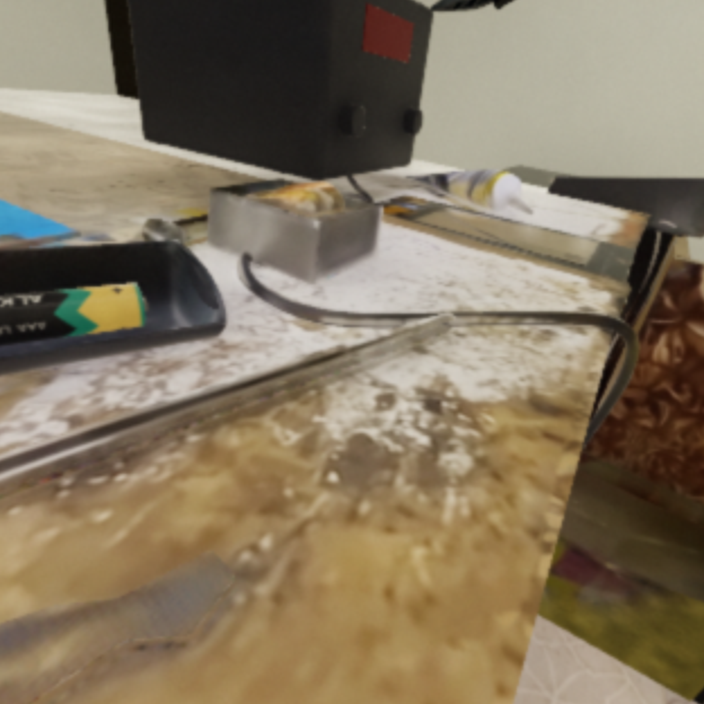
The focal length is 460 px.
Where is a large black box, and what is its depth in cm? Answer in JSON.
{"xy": [332, 46], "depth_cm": 30.2}
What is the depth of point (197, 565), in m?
0.060
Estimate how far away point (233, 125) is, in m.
0.354
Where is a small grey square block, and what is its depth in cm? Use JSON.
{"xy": [319, 244], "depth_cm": 14.5}
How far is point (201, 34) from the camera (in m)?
0.337
